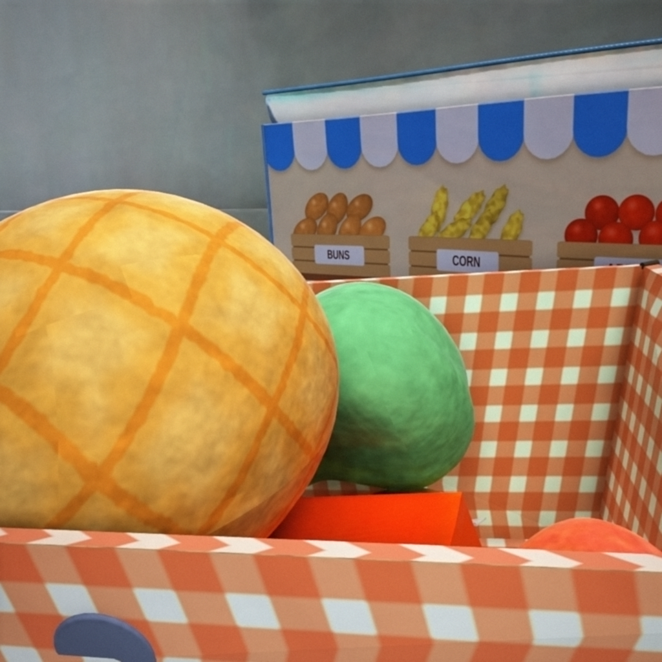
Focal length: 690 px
Camera distance of the point at (639, 490), in centimetres?
20.9
Find the depth of the point at (439, 608). Use centimetres.
8.6
Which object lies further away from the lens, the point at (33, 43) or the point at (146, 202)?
point at (33, 43)
Can you tell if the point at (15, 117) is more than 200 centimetres away from the camera?
no
